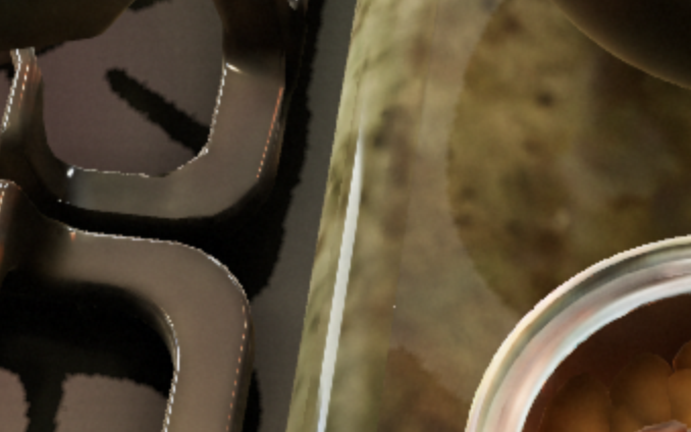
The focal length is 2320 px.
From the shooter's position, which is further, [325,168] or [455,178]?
[325,168]

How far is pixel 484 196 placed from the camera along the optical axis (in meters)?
0.430

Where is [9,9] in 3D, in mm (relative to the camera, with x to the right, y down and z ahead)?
(-44, -27, 307)

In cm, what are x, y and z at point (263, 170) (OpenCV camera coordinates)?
(-2.1, -1.2, 60.2)

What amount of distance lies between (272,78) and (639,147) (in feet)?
0.641

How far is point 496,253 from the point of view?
42.4 cm

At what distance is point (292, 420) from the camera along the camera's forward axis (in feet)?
1.369

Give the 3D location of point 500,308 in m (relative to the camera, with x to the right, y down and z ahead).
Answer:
(0.028, 0.017, 0.417)

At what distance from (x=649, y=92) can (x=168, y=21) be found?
0.246 meters

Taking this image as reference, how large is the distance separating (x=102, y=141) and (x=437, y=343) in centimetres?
24.4

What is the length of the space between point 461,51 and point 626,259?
108 millimetres

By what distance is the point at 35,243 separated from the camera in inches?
22.91

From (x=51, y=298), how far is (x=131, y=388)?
0.031 m

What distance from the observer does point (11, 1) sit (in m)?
0.304

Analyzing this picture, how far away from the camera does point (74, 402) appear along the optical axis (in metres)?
0.597

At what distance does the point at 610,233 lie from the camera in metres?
0.426

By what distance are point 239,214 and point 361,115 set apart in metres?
0.159

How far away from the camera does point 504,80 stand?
0.445m

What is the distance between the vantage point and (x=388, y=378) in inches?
16.14
